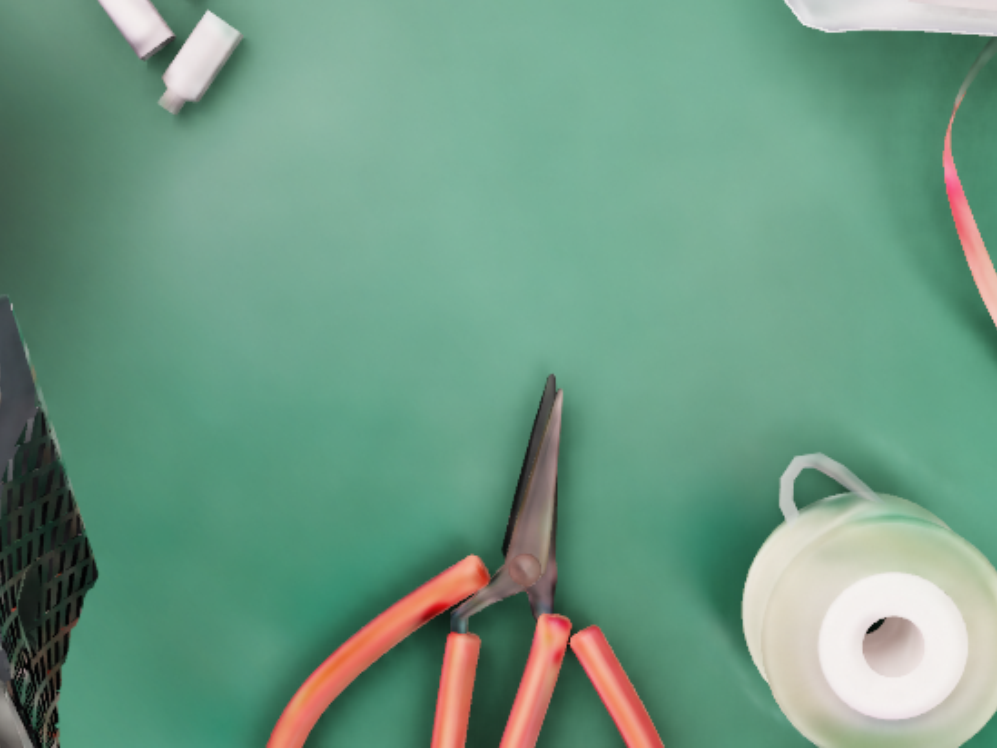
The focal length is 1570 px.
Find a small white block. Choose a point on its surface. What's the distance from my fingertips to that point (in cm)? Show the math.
Where the fingertips would meet: at (599, 284), depth ≈ 13.3 cm
Small white block: at (213, 55), depth ≈ 30.8 cm
Forward = object depth − fingertip depth = 30.8 − 13.3 = 17.5 cm
Right of the fingertips ≈ -6.6 cm
Down from the fingertips ≈ -5.3 cm
Straight-line distance = √(forward² + right² + down²) = √(17.5² + (-6.6)² + (-5.3)²) = 19.4 cm
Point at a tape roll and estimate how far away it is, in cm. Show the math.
Position in the image: (936, 620)
Edges: (811, 740), (931, 513)
Size in the image = √((931 − 811)² + (740 − 513)²) = 257 px
Physical size ≈ 4.7 cm
Depth = focal length × physical size / size in the image = 1570 × 4.7 / 257 = 28.7 cm
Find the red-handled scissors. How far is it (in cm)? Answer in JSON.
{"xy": [527, 521], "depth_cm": 31.1}
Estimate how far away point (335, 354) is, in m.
0.316
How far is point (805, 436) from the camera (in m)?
0.315
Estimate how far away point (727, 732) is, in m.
0.319
